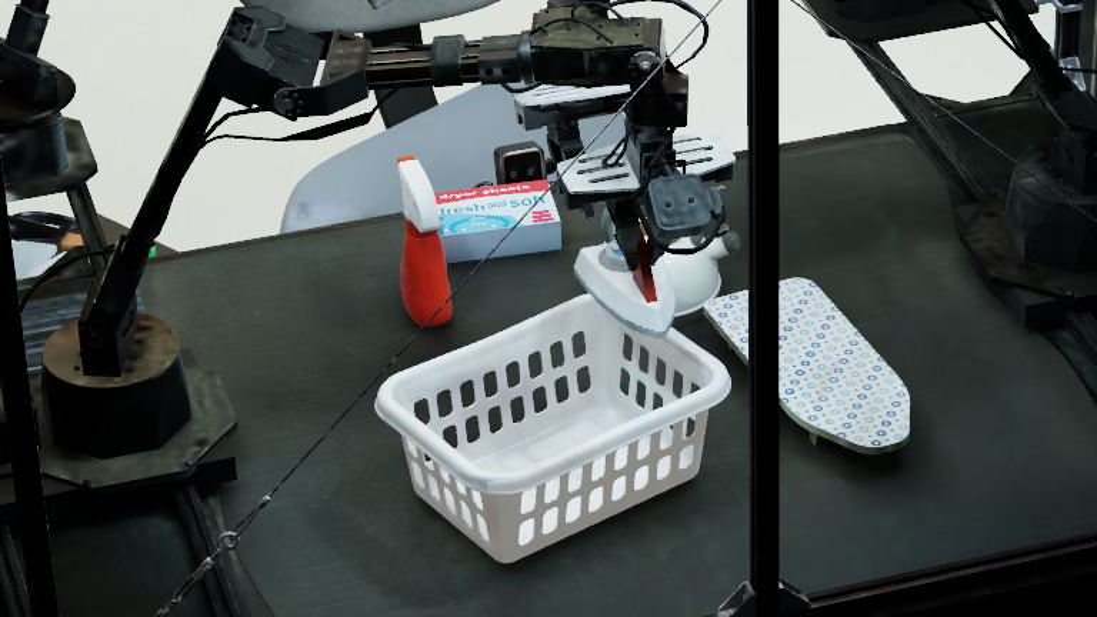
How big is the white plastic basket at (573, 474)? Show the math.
True size: about 28.9 cm
Edge pixels: (414, 486), (705, 351)
Apparent size = sqrt((705 - 414)^2 + (486 - 351)^2) = 321 px
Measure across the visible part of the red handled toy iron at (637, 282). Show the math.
True size: about 6.9 cm
Edge pixels: (603, 308), (664, 262)
Apparent size = sqrt((664 - 603)^2 + (308 - 262)^2) = 76 px
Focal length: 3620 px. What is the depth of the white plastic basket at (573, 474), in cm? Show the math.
Distance from the camera = focal length * true size / apparent size = 3620 * 28.9 / 321 = 325.9 cm
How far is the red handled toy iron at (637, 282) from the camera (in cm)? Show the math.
Distance from the camera = focal length * true size / apparent size = 3620 * 6.9 / 76 = 328.7 cm
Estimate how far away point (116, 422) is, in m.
3.216
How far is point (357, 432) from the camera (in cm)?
333.3
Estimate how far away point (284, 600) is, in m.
3.129
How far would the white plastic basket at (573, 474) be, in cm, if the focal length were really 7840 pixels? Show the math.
Distance from the camera = focal length * true size / apparent size = 7840 * 28.9 / 321 = 705.8 cm
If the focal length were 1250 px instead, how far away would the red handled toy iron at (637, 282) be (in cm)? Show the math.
Distance from the camera = focal length * true size / apparent size = 1250 * 6.9 / 76 = 113.5 cm
